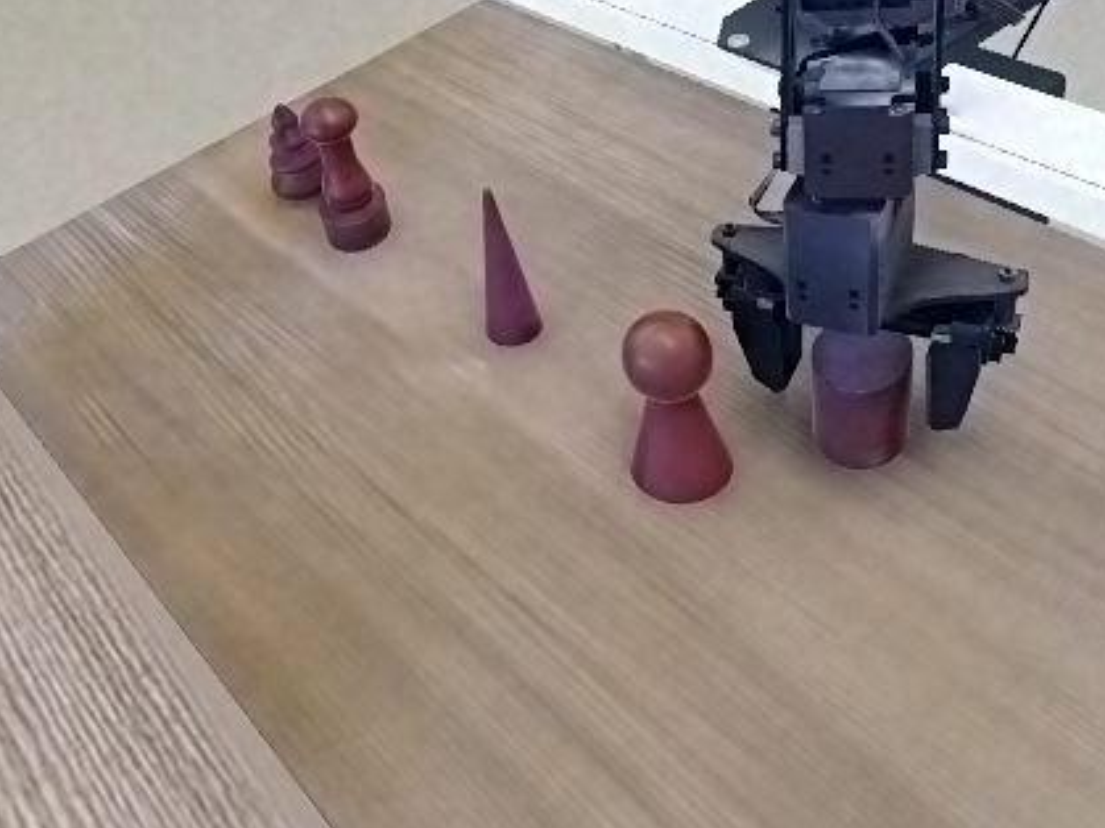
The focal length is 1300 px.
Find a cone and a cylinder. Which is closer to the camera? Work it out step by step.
Cone: at (502, 267), depth: about 54.3 cm
Cylinder: at (871, 402), depth: about 45.2 cm
Depths: 45.2 < 54.3
Closer: cylinder
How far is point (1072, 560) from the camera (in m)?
0.427
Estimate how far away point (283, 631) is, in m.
0.470
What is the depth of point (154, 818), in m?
0.278
